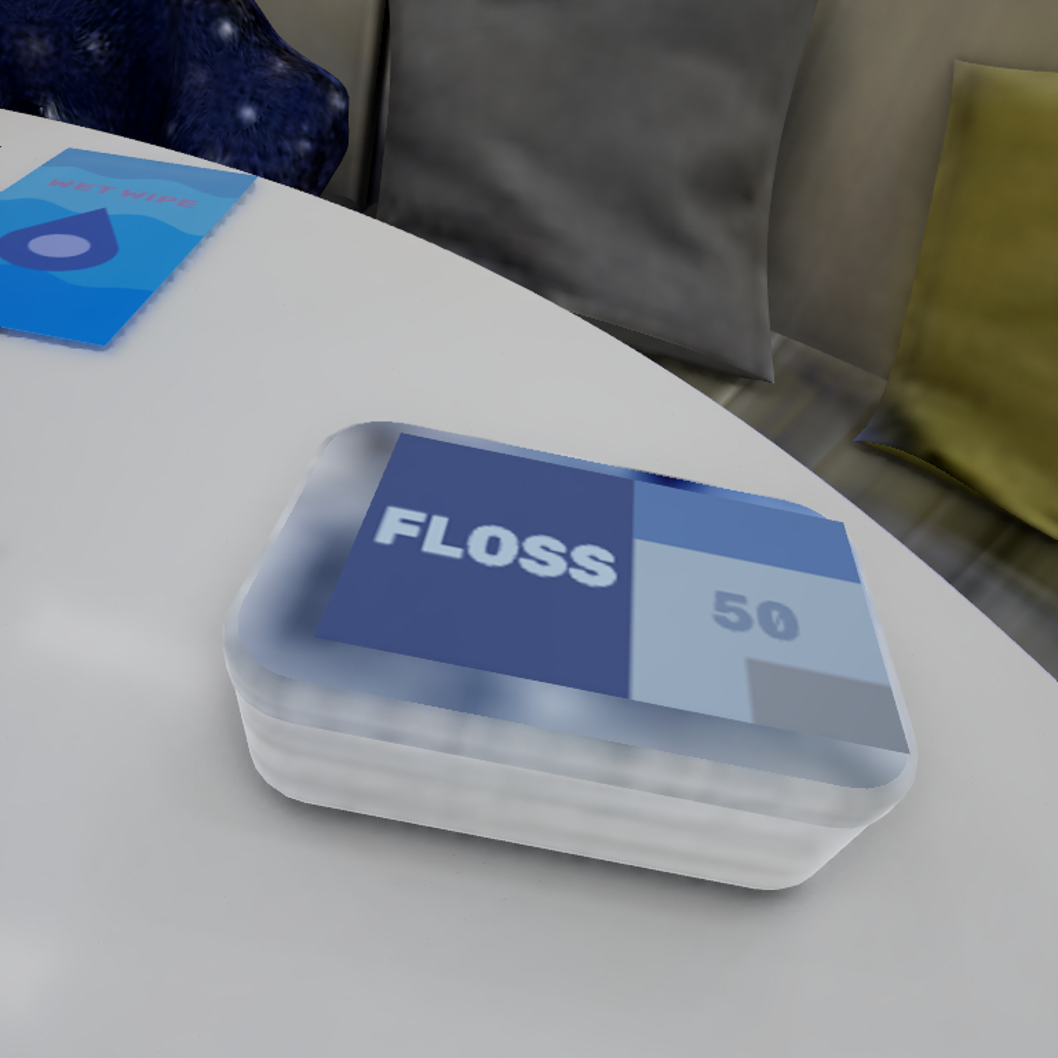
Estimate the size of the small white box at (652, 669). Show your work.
Real size ≈ 9.0 cm
Edge pixels: (239, 590), (908, 718)
Apparent size = √((908 − 239)² + (718 − 590)²) = 681 px
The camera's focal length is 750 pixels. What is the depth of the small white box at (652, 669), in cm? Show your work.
Distance = focal length × real size ÷ apparent size = 750 × 9.0 ÷ 681 = 9.9 cm
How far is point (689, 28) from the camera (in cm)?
62.2
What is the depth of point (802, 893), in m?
0.115
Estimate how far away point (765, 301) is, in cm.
65.5
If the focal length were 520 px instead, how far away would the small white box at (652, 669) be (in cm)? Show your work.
Distance = focal length × real size ÷ apparent size = 520 × 9.0 ÷ 681 = 6.9 cm
